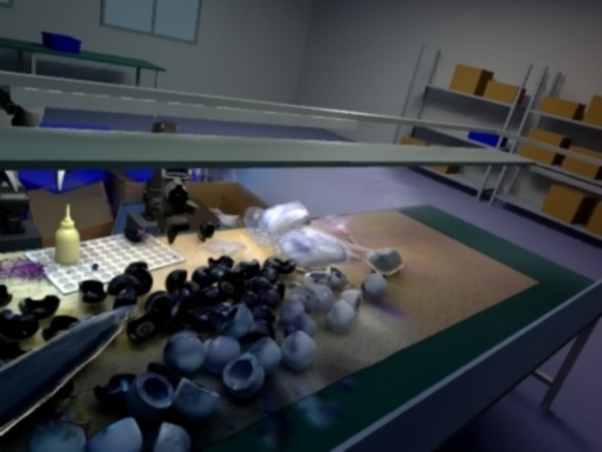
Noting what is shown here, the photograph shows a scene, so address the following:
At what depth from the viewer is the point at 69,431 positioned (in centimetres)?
70.4

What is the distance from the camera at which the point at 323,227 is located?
1.989 meters

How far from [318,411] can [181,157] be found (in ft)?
2.091

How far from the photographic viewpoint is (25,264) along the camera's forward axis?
47.30 inches

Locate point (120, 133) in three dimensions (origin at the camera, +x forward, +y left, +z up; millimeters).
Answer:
(1030, 425, 217)

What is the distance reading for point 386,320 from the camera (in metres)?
1.374

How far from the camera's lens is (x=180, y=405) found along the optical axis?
834mm

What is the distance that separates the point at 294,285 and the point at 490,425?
1374mm

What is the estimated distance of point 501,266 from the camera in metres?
2.029

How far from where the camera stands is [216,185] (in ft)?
9.912

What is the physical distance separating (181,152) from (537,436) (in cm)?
215.3

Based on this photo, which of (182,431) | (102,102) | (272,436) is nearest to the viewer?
(182,431)

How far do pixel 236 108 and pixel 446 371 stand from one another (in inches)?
36.96

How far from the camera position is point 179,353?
933 mm

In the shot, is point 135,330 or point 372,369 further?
point 372,369

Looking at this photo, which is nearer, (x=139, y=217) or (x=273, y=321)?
(x=273, y=321)

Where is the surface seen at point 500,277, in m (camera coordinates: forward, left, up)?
(1.908, -0.869, -0.223)
